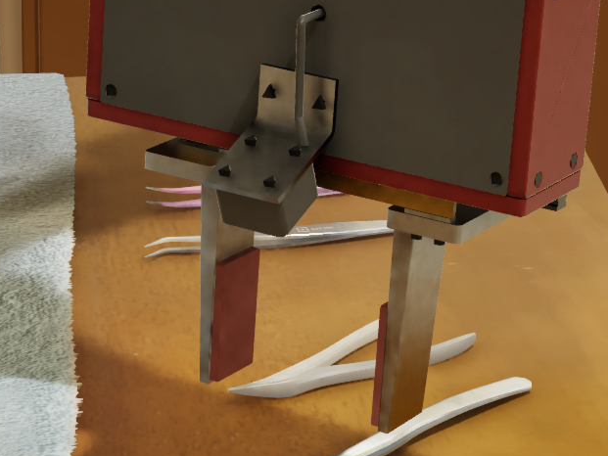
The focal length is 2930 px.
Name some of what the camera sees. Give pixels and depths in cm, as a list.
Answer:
- steel nippers [273,386]: 102.3 cm
- straight steel tweezers [462,403]: 101.1 cm

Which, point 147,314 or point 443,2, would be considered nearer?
point 443,2

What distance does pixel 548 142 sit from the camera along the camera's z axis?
2.920ft

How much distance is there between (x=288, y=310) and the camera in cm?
109.4

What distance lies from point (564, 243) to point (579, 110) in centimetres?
25.8

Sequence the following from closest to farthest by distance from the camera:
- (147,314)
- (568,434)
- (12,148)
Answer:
(568,434)
(147,314)
(12,148)

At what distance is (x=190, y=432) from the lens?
1.00m

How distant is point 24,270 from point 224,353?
14.8cm

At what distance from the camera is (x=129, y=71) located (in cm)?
94.5

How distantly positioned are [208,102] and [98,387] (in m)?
0.14

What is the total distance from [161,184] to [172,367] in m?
0.17

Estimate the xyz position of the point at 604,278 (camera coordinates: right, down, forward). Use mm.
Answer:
(116, 19, 1128)

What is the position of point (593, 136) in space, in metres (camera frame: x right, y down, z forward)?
(0.265, -0.084, 2.677)

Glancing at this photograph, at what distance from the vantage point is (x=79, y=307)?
1.09 m

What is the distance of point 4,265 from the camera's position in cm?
110.0

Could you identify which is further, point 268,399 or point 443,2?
point 268,399

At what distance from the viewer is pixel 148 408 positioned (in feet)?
3.34

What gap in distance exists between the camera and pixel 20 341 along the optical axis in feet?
3.41
